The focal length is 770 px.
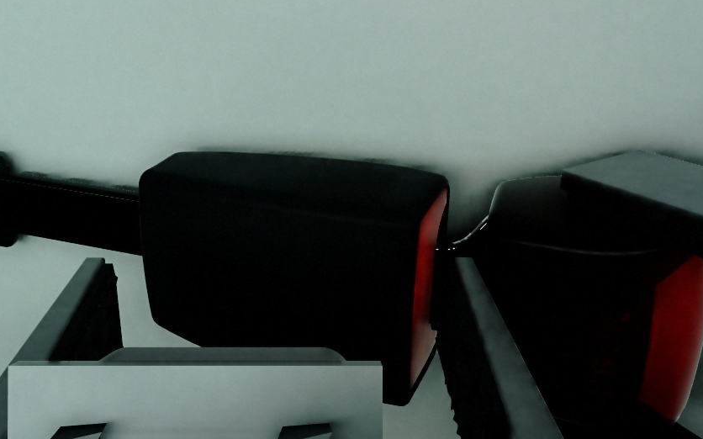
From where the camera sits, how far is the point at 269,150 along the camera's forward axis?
0.20 metres

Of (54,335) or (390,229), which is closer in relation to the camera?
(54,335)

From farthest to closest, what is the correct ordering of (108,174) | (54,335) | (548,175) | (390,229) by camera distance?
(108,174)
(548,175)
(390,229)
(54,335)

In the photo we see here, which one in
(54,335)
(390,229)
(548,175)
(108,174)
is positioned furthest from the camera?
(108,174)

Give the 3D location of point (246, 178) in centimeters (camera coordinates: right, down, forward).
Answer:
(-2.4, -0.9, 17.4)

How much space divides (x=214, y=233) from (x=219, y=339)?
2.9 cm

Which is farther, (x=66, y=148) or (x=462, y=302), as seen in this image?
(x=66, y=148)

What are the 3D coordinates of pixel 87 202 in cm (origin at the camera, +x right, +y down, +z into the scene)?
(-7.3, -0.5, 20.8)

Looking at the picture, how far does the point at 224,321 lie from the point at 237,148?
0.04 meters

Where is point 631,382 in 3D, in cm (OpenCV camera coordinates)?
(5.7, 3.3, 15.9)

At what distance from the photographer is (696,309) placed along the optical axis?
15.5cm

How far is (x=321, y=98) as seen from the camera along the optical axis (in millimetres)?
186

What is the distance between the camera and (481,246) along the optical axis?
17.2 cm

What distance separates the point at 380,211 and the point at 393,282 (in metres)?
0.01

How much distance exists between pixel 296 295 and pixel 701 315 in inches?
3.29

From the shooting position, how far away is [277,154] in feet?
0.62

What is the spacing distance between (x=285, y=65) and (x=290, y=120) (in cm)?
1.4

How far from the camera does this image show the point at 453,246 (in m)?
0.17

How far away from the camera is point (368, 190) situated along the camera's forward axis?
0.17 metres

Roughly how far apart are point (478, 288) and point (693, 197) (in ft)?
0.14

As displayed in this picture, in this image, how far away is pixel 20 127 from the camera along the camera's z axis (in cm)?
21.4

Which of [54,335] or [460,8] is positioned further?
[460,8]

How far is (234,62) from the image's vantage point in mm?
189
